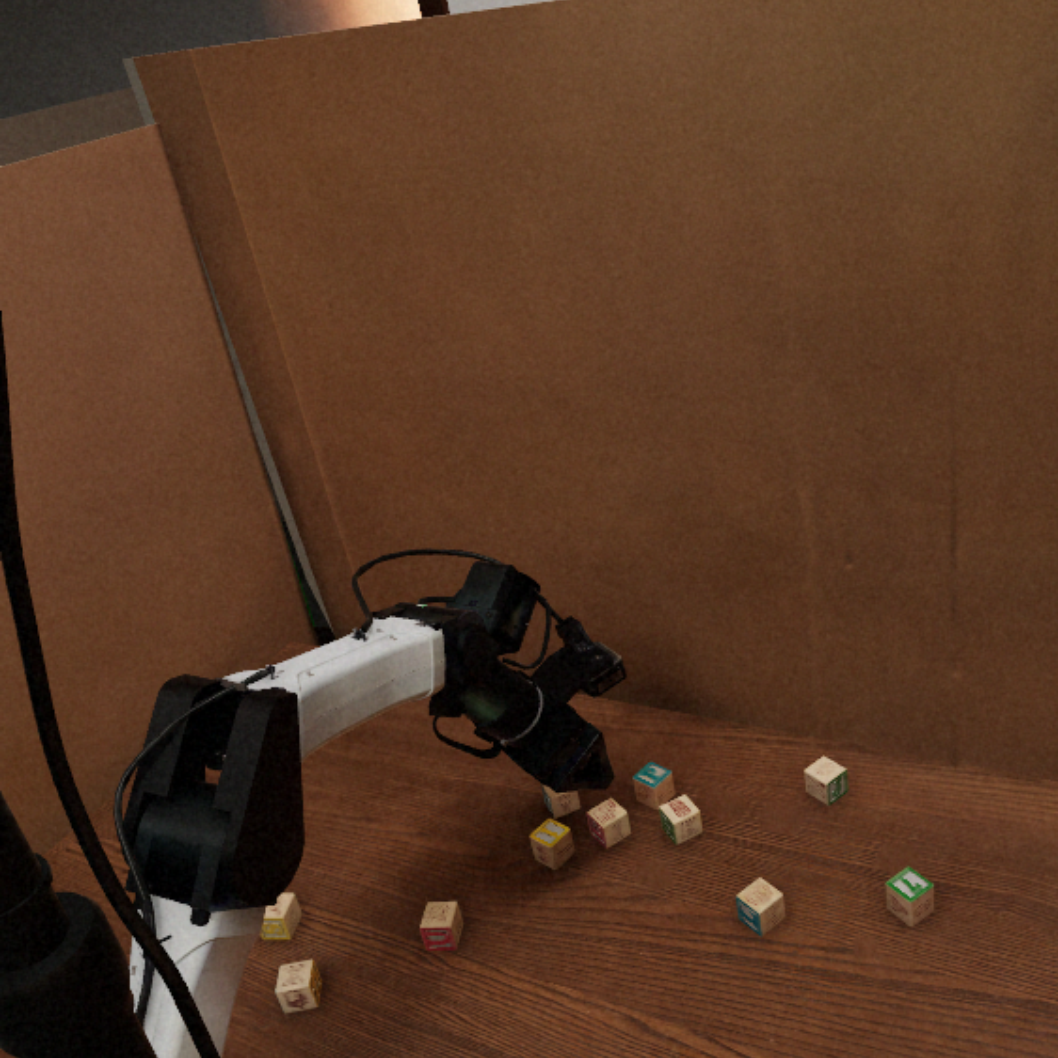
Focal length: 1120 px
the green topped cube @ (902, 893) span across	4.6 centimetres.
